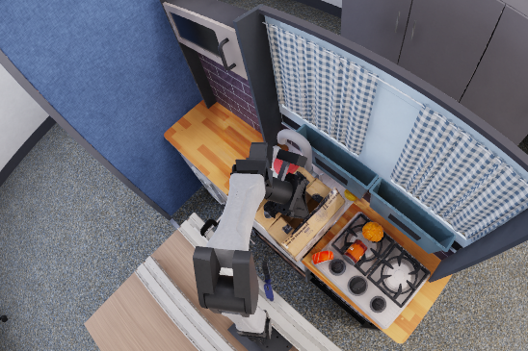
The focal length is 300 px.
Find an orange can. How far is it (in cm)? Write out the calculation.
Position in the image: (356, 250)
Edge pixels: (346, 261), (363, 242)
Size in pixels = √((363 − 346)² + (261 − 242)²) = 25 px
Physical size ≈ 7.2 cm
Distance = focal length × physical size / size in pixels = 300 × 7.2 / 25 = 86.4 cm
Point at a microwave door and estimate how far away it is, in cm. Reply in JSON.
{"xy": [224, 37], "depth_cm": 64.3}
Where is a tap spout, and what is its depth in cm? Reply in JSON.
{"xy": [302, 143], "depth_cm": 78.9}
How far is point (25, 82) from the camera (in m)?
0.59
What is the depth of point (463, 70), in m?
1.27
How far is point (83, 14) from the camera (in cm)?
61.0
